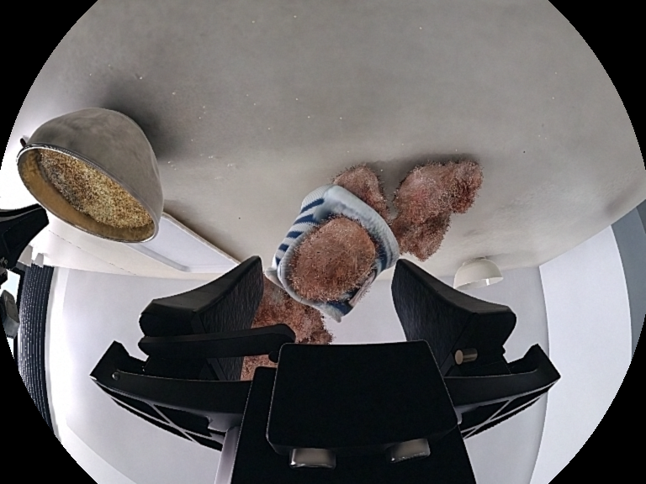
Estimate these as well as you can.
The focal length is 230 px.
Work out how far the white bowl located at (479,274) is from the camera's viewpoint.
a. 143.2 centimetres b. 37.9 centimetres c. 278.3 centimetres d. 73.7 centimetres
b
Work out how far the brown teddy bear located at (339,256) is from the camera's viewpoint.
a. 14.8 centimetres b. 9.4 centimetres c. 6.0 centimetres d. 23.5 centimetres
b
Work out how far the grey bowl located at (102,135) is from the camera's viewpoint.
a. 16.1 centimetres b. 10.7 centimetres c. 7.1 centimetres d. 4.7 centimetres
c
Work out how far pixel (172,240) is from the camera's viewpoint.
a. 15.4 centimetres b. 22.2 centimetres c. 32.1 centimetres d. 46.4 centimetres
c
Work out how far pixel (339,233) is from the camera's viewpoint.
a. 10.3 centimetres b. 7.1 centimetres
a
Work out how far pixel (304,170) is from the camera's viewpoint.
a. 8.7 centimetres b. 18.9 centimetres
b
